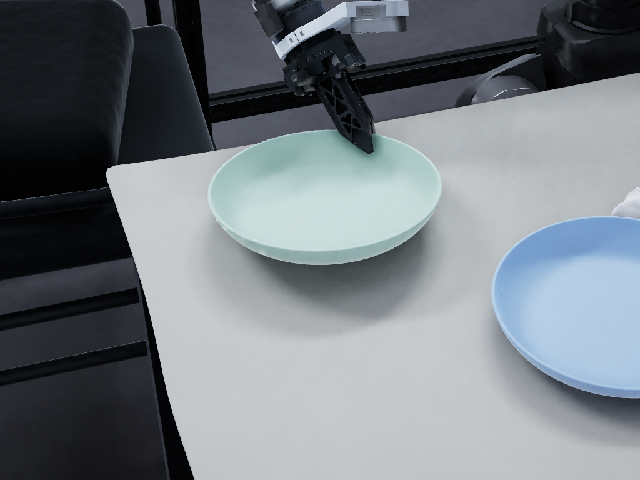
The green plate at 294,178 has a depth from the camera of 1.185 m.
From the camera's viewpoint, the closer of point 181,444 and point 422,246 is point 422,246.
The estimated depth of point 247,235 from the camera is 1.111 m.
